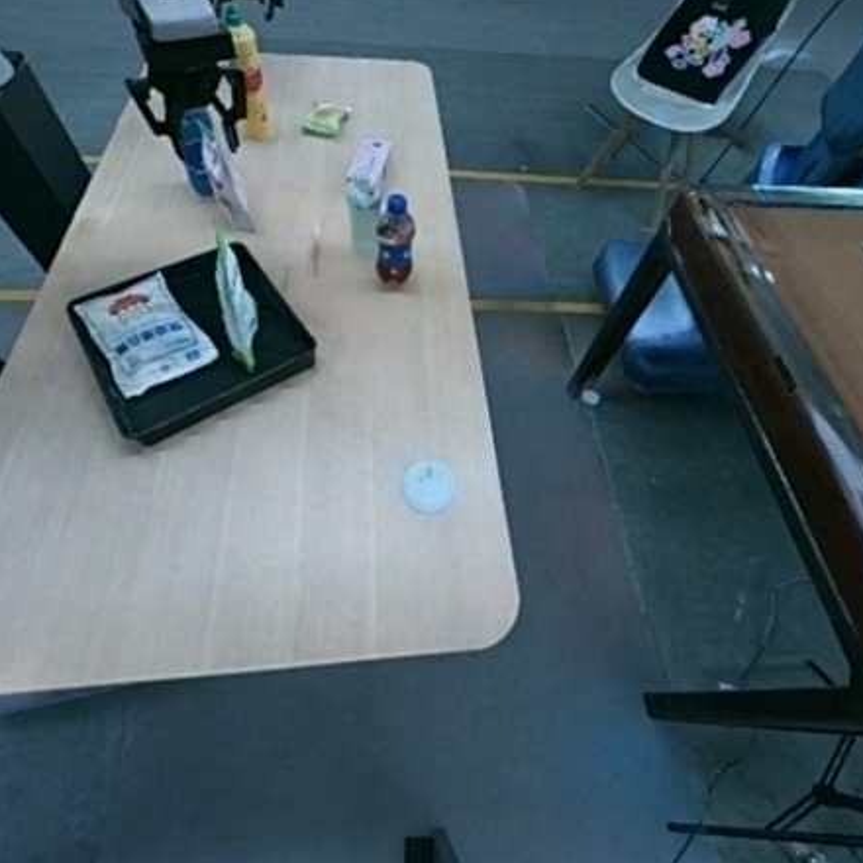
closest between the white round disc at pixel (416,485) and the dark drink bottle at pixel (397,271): the white round disc
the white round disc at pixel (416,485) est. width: 0.08 metres
